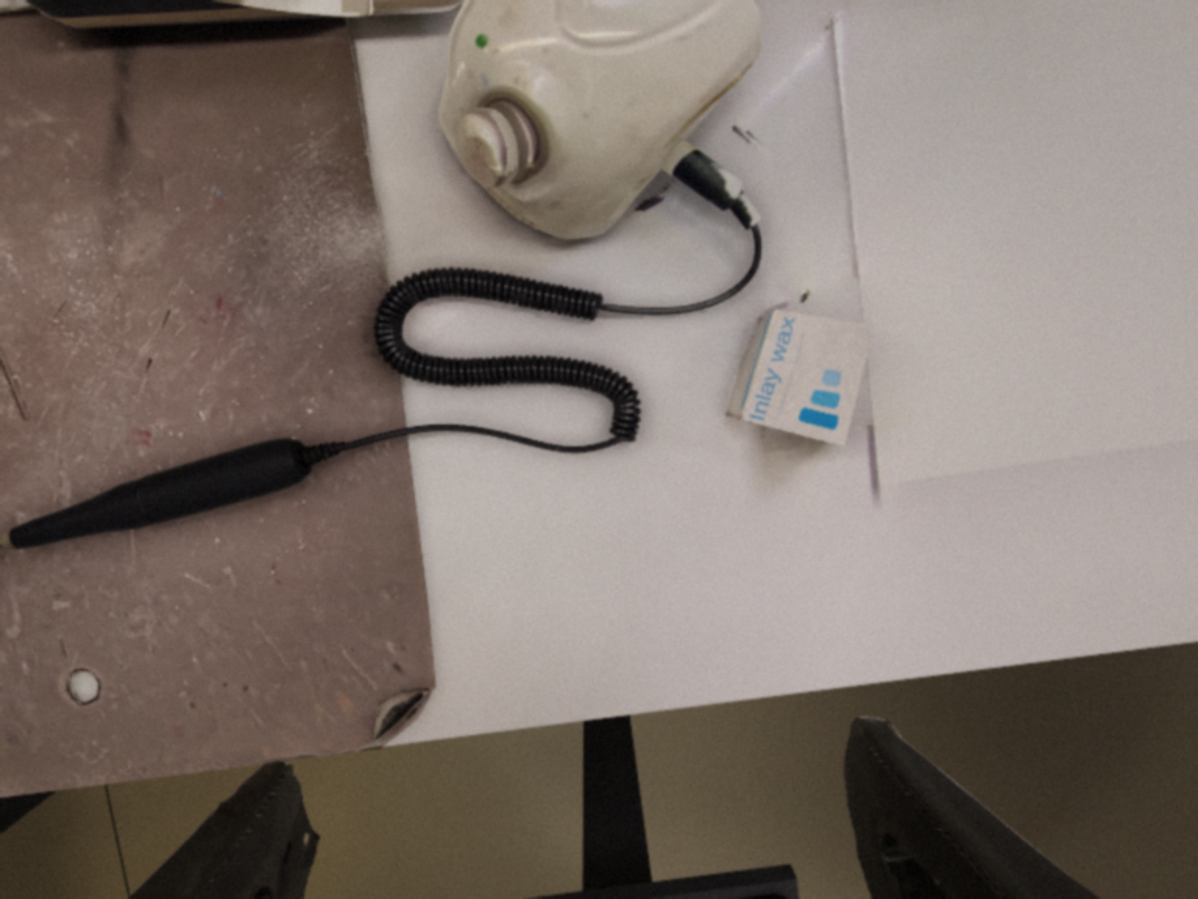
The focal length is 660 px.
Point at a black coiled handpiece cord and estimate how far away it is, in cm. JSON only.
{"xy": [548, 298], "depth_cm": 34.3}
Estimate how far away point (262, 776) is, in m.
0.087
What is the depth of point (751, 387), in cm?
31.8
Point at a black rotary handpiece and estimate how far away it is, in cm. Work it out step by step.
Pixel: (169, 493)
Edges: (165, 470), (179, 519)
Size in the image = √((179 − 165)² + (519 − 470)²) = 51 px
Real size ≈ 2.7 cm
Depth = focal length × real size / size in the image = 660 × 2.7 / 51 = 34.9 cm
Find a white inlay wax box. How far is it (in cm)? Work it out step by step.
Pixel: (777, 375)
Edges: (741, 356), (859, 386)
Size in the image = √((859 − 741)² + (386 − 356)²) = 122 px
Real size ≈ 6.3 cm
Depth = focal length × real size / size in the image = 660 × 6.3 / 122 = 34.1 cm
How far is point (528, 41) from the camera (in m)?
0.271
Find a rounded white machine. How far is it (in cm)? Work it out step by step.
Pixel: (610, 106)
Edges: (438, 120), (703, 120)
Size in the image = 703 − 438 = 265 px
Real size ≈ 12.5 cm
Depth = focal length × real size / size in the image = 660 × 12.5 / 265 = 31.1 cm
